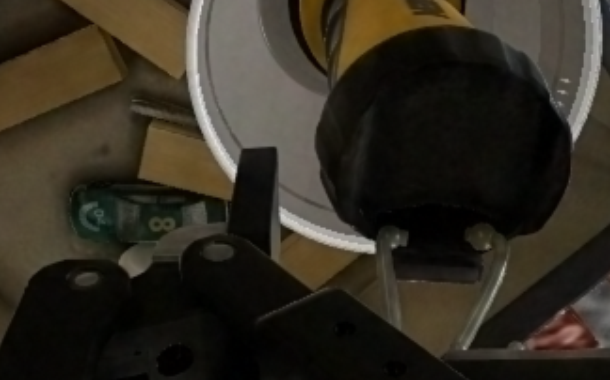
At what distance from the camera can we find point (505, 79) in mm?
158

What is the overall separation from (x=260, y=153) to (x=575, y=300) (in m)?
0.164

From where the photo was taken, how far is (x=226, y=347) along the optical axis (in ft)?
0.394

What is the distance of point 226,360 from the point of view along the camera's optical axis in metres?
0.121

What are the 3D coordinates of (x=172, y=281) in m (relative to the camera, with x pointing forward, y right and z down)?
(0.122, -0.020, 0.014)

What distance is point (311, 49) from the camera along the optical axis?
0.989 feet

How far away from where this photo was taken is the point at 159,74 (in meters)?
0.361

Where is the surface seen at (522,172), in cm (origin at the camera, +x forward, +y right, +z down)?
(16.9, 4.6, -0.4)

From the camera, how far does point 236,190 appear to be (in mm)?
141

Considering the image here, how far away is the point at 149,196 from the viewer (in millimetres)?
367

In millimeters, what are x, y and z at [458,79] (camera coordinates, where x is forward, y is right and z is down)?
(157, 30, -21)

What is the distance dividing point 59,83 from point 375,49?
216 mm

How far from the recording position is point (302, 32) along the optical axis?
0.309 meters

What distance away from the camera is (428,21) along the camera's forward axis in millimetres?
189
